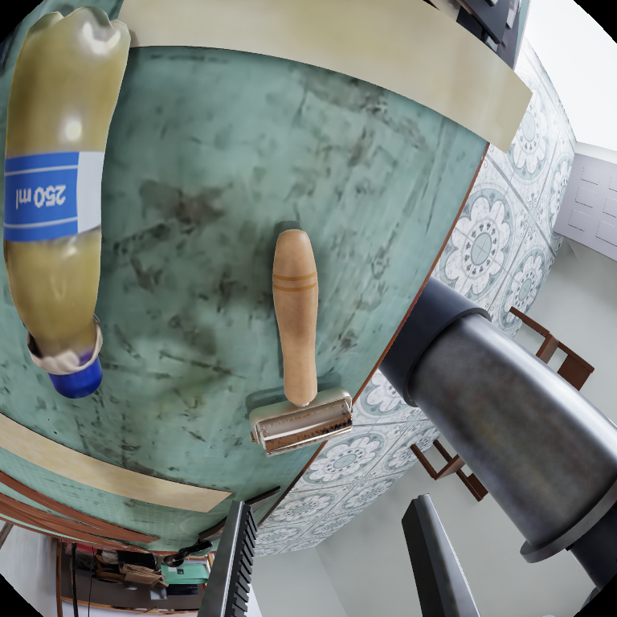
Query: Is my hand nearer to the hand roller at (290, 279) or to the cream leather strip at (111, 474)?
Result: hand roller
Query: Is my hand nearer to the surface at (475, 389) or to the surface at (286, 140)?
Result: surface at (286, 140)
Query: Before approaching the surface at (206, 256), how far must I move horizontally and vertically to be lined up? (Unit: centimeters) No need to be exact. Just the number. Count right and down as positive.
Result: [-6, -9]
Query: The surface at (206, 256): still ahead of the fingertips after they advance 4.2 centimetres in the direction they face?
Result: yes
